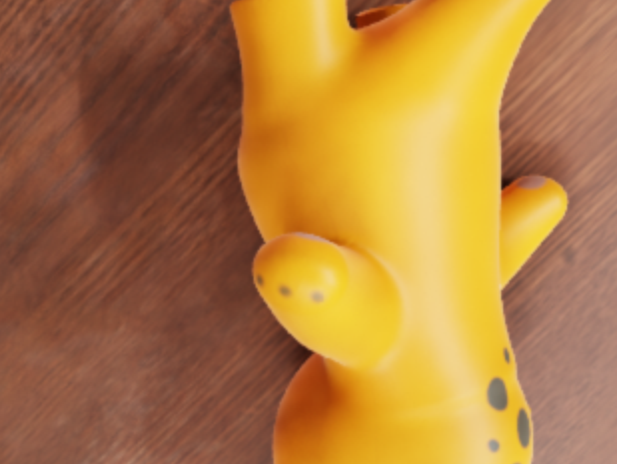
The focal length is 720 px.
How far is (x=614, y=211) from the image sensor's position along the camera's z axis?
195 mm

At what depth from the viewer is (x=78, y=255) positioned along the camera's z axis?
0.702ft

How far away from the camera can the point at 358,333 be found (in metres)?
0.138

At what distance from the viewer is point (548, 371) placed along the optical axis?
204 millimetres

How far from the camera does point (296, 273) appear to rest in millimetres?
120

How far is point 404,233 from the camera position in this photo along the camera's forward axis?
145 millimetres

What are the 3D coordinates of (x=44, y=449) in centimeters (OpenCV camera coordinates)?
(-7.5, 6.5, 22.5)

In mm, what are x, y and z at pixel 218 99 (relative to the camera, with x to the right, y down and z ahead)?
(-22, -35, 203)

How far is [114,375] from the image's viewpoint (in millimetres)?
219

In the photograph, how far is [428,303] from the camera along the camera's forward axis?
0.148m

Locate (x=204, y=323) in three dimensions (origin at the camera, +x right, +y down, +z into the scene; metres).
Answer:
(-0.028, 0.027, 0.213)

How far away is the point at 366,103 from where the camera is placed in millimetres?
142
